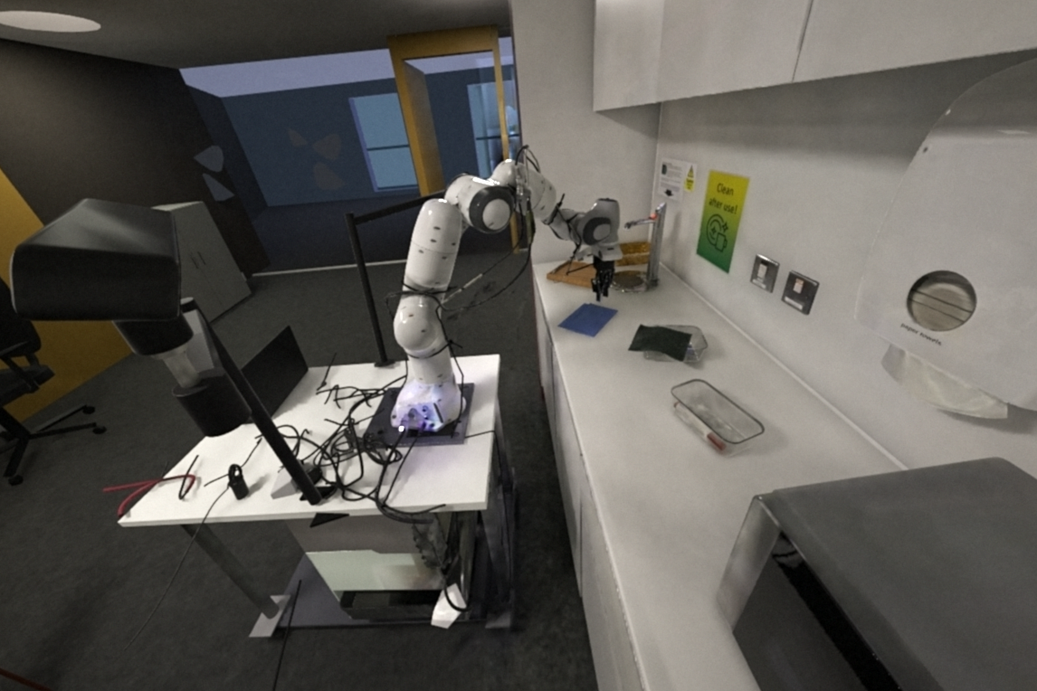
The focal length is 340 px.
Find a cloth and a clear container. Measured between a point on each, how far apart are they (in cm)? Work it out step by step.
Cloth: at (659, 342), depth ≈ 93.5 cm
Clear container: at (729, 420), depth ≈ 75.1 cm
Offset across the image ≈ 17.5 cm
Depth offset = 93.5 - 75.1 = 18.4 cm
Distance = √(offset across the image² + depth offset²) = √(17.5² + 18.4²) = 25.4 cm
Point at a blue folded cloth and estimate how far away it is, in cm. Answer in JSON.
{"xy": [593, 321], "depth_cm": 117.7}
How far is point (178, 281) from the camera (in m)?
0.15
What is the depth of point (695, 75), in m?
0.67
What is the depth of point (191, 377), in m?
0.23
